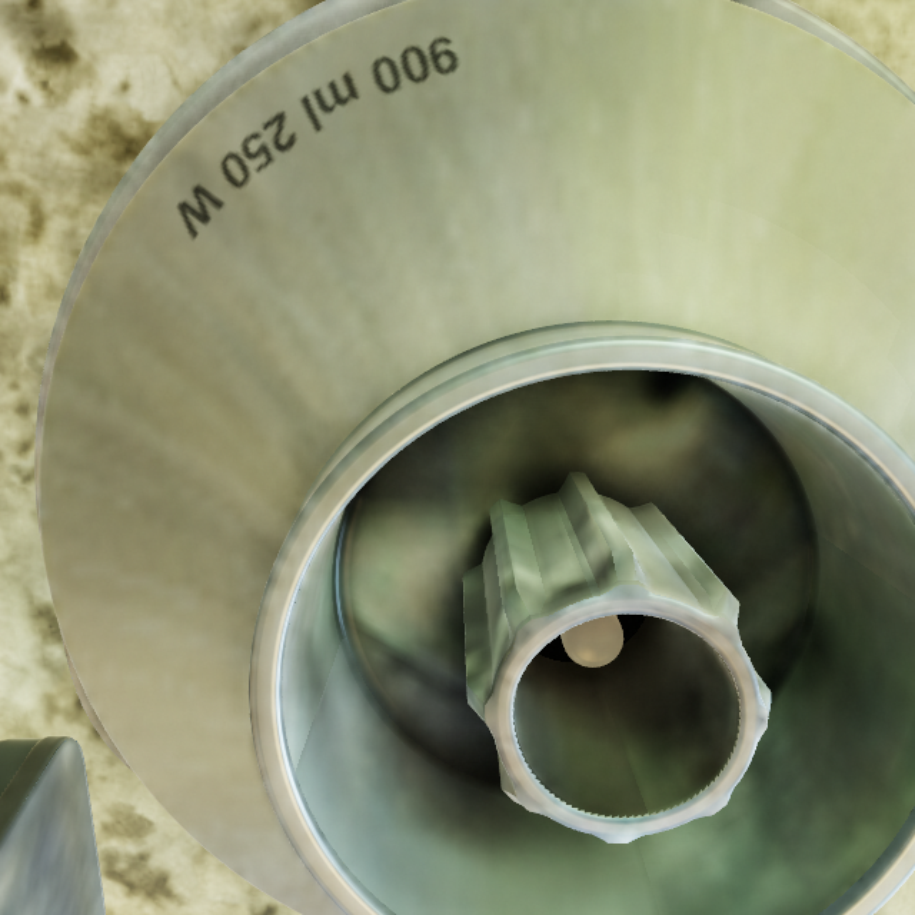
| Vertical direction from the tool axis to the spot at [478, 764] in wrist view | Down |
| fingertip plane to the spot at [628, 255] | 0.9cm |
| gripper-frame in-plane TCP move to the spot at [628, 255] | Right by 0.3cm / up by 4.3cm |
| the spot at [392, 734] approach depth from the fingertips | 1.3cm |
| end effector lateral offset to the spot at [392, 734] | Left by 1.8cm |
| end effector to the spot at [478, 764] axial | 1.4cm |
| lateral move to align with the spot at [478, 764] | Left by 0.9cm |
